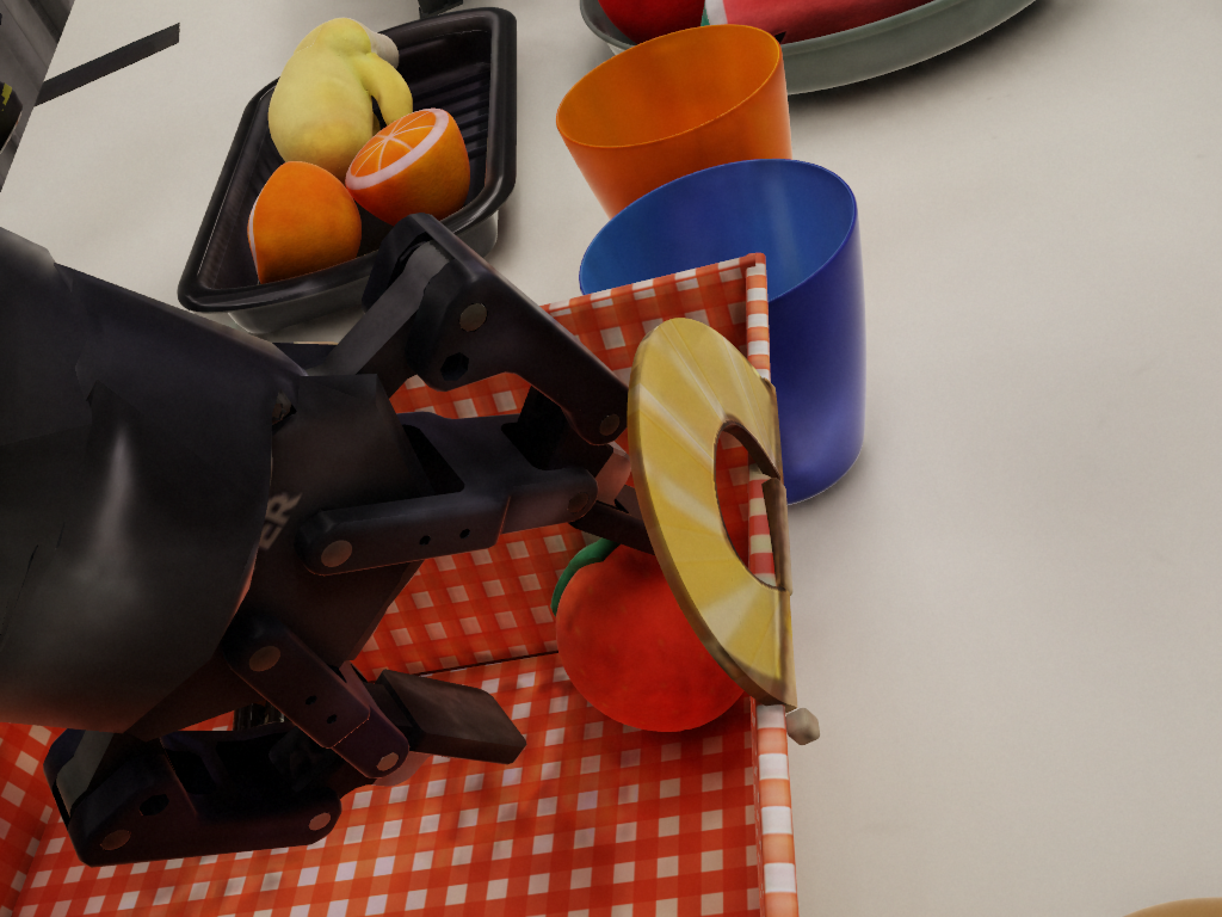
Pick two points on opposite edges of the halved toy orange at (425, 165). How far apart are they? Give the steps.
True size: about 5.3 cm
Endpoints: (355, 201), (465, 146)
Size in pixels = sqrt((465 - 355)^2 + (201 - 146)^2) = 123 px
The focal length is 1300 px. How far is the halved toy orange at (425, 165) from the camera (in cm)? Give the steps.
Depth = focal length * true size / size in pixels = 1300 * 5.3 / 123 = 56.0 cm
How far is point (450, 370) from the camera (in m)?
0.23
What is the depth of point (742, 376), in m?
0.26
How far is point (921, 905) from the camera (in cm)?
28.1
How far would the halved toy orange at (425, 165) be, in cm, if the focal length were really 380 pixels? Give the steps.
Depth = focal length * true size / size in pixels = 380 * 5.3 / 123 = 16.4 cm
